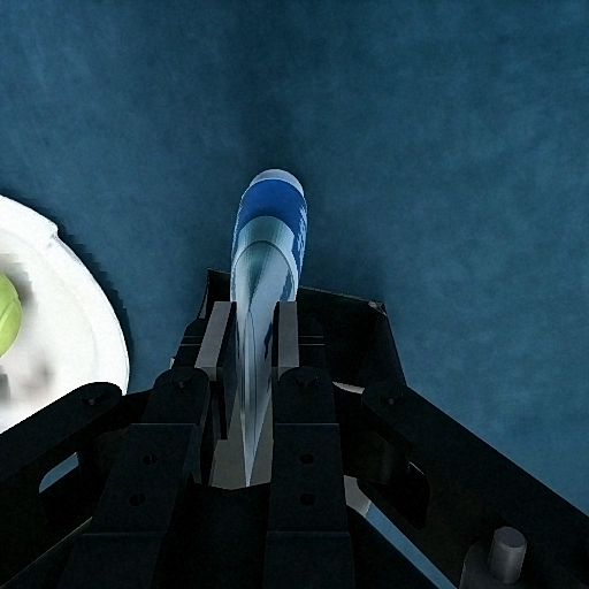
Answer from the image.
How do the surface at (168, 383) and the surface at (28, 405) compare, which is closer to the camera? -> The surface at (168, 383).
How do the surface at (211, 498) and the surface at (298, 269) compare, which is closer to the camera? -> The surface at (211, 498).
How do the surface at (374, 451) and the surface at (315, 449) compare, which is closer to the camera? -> The surface at (315, 449).
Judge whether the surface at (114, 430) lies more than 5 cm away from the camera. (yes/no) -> Yes.
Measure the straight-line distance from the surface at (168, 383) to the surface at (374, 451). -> 4.7 cm.
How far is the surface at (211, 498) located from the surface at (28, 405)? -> 33.9 cm.
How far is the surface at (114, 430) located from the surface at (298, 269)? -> 10.6 cm.
